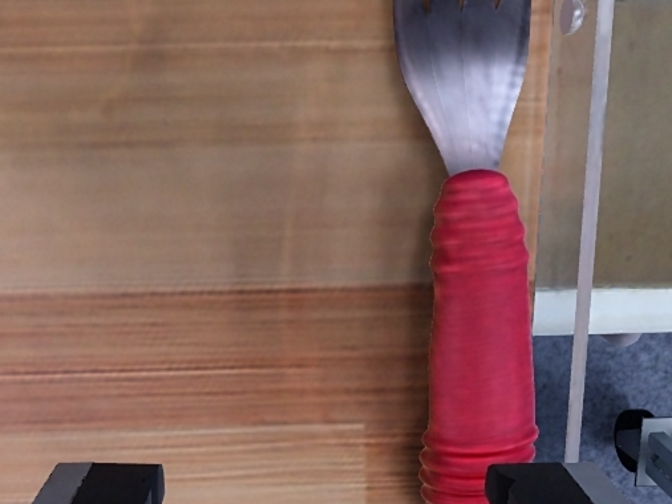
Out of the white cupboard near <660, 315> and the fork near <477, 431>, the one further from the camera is the white cupboard.
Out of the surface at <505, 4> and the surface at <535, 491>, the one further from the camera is the surface at <505, 4>.
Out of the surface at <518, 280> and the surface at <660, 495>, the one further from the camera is the surface at <660, 495>.
